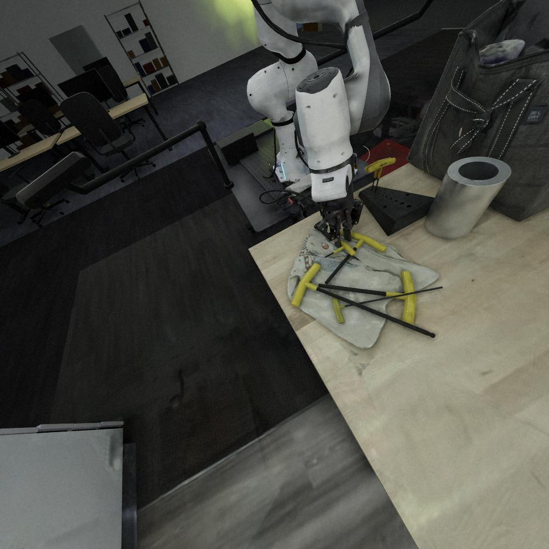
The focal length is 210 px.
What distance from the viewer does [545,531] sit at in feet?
0.869

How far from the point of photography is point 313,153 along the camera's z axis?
38.7 centimetres

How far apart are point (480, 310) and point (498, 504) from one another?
0.985 feet

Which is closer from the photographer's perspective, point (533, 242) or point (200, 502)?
point (533, 242)

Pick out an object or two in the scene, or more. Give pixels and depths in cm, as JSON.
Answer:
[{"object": "black wedge holder", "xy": [393, 212], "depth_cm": 55.6}, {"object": "large yellow hex key", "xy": [298, 299], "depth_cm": 50.7}]

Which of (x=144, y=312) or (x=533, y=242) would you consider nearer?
(x=533, y=242)

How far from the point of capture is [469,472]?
0.306 m

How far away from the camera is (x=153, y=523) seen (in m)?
1.026

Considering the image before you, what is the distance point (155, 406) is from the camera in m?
1.339

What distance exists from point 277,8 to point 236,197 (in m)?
0.720

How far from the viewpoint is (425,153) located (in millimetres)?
593

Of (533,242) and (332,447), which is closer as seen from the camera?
(533,242)

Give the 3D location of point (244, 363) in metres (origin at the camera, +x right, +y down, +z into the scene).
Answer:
(-0.195, 0.581, 1.352)

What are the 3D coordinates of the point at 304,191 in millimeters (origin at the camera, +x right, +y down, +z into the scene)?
(74, -205, 511)

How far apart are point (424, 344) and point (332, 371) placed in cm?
19.0

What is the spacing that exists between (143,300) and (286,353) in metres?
1.410

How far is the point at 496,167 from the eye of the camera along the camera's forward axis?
1.363ft

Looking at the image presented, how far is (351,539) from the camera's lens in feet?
2.790
